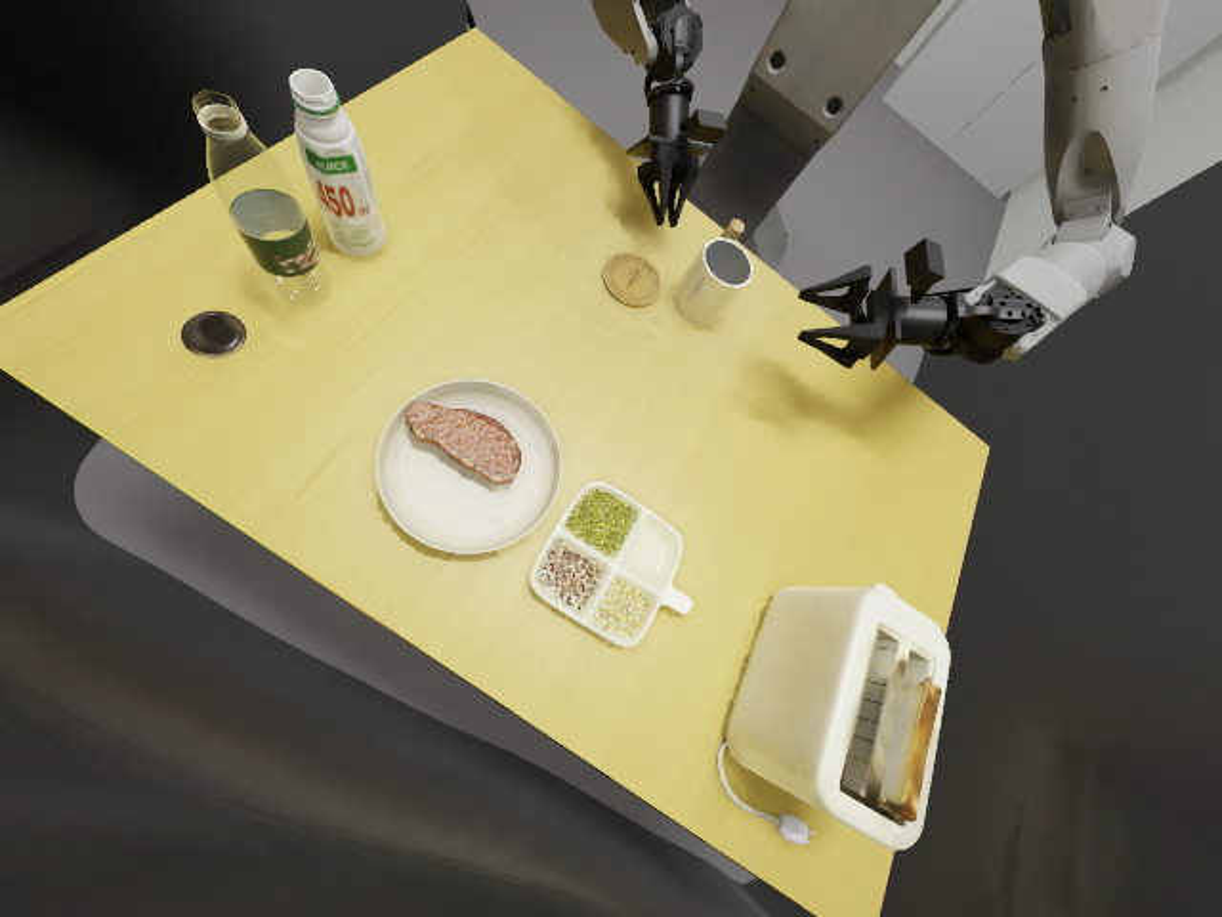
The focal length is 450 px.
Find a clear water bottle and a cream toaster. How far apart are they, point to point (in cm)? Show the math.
Clear water bottle: at (256, 209), depth ≈ 41.1 cm
Cream toaster: at (835, 757), depth ≈ 41.6 cm
Offset across the image ≈ 73.4 cm
Depth offset = 41.6 - 41.1 = 0.5 cm
Distance = √(offset across the image² + depth offset²) = √(73.4² + 0.5²) = 73.4 cm
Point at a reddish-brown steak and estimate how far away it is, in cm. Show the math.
Position in the image: (487, 453)
Opposite edges: (410, 406), (517, 468)
Span in the image = √((517 - 410)² + (468 - 406)²) = 124 px
True span ≈ 14.0 cm
Distance from the camera = focal length × true span / span in the image = 450 × 14.0 / 124 = 50.8 cm
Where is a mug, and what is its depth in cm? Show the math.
Position in the image: (697, 300)
Opposite edges: (697, 255), (738, 294)
Span in the image = √((738 - 697)² + (294 - 255)²) = 57 px
True span ≈ 8.1 cm
Distance from the camera = focal length × true span / span in the image = 450 × 8.1 / 57 = 63.9 cm
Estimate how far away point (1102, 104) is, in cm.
63.6
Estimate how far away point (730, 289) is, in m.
0.638
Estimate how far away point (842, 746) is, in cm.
42.1
